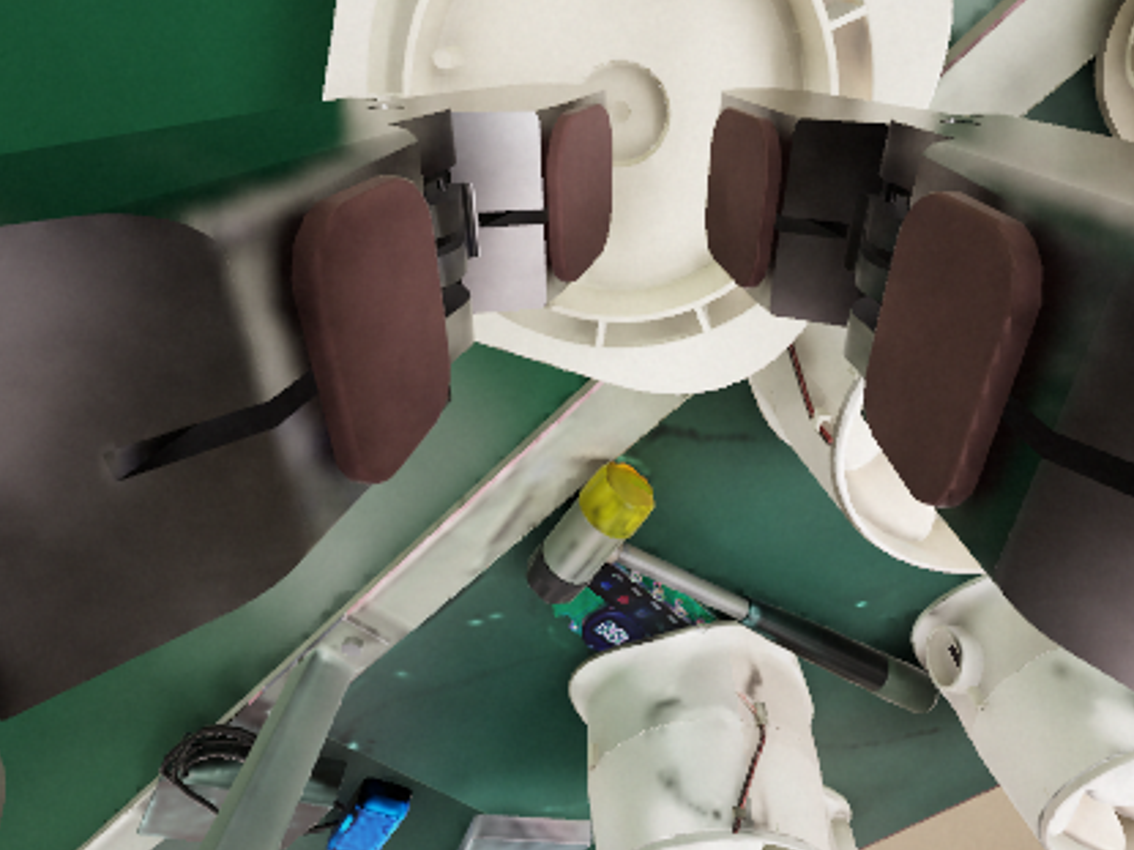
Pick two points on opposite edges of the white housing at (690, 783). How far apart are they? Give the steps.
True size ≈ 12.2 cm
Edges: (590, 800), (819, 763)
Size in the image = sqrt((819 - 590)^2 + (800 - 763)^2) = 232 px
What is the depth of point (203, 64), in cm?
23.9
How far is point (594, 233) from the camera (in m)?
0.13
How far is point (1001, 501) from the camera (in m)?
0.06
